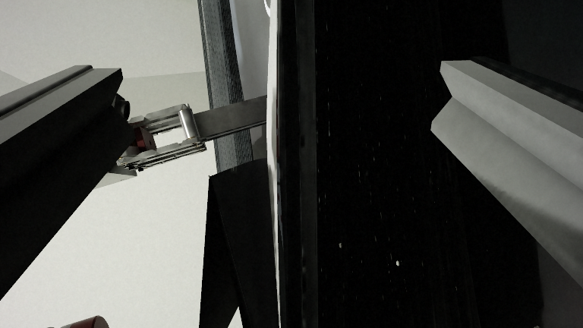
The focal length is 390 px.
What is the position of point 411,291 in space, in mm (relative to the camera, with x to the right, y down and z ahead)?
(90, 96, 294)

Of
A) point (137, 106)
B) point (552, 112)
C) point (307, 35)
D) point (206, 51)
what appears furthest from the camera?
point (137, 106)

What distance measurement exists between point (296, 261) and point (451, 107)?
8.4 centimetres

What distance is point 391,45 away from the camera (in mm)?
295

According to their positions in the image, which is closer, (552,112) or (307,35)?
(552,112)

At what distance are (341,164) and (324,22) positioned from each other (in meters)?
0.113

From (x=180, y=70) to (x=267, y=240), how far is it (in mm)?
1043

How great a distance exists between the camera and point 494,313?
0.257 metres

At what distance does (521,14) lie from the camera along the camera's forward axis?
0.203 metres

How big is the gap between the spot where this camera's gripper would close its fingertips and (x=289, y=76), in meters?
0.052

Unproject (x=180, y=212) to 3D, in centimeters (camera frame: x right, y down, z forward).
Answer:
(-55.9, 24.6, 194.9)

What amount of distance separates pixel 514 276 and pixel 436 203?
6.7cm

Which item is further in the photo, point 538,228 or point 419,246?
point 419,246

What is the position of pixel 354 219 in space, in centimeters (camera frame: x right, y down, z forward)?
(4.9, 4.3, 30.0)

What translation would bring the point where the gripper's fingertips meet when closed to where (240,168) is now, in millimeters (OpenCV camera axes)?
(-17, 26, 32)

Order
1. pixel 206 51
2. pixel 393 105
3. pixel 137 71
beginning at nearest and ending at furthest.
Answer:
pixel 393 105 → pixel 206 51 → pixel 137 71

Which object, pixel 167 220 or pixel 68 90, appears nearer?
pixel 68 90

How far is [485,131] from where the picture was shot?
8.6cm

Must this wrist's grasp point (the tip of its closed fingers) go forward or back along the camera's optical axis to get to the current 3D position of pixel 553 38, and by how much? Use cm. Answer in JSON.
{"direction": "forward", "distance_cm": 6.7}

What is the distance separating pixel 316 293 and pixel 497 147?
0.068 meters

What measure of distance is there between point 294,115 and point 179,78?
112.7 centimetres

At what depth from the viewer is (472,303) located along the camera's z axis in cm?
26.9

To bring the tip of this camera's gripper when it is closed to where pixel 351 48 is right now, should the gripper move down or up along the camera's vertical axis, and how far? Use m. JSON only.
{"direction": "up", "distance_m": 0.066}

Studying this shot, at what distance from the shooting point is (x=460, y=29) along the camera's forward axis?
0.256 m

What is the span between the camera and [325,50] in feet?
1.002

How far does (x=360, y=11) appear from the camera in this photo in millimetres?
299

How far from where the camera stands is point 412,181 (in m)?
0.290
